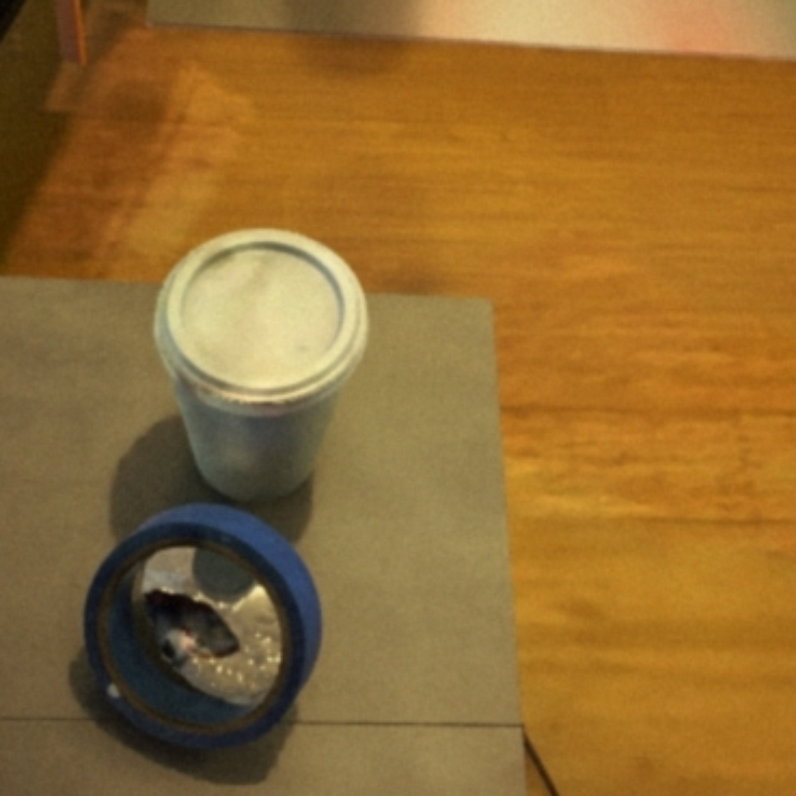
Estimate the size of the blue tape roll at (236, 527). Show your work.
Real span ~ 9.8 cm
Edge pixels: (136, 724), (268, 526)
Span in pixels = sqrt((268 - 136)**2 + (724 - 526)**2) = 238 px
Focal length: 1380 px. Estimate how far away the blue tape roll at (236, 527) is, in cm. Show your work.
Distance = focal length * real span / span in pixels = 1380 * 9.8 / 238 = 56.8 cm
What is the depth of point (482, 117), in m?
1.80
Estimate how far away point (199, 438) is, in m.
0.59
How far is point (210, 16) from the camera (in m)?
1.83
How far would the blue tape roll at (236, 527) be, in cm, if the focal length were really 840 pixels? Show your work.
Distance = focal length * real span / span in pixels = 840 * 9.8 / 238 = 34.6 cm
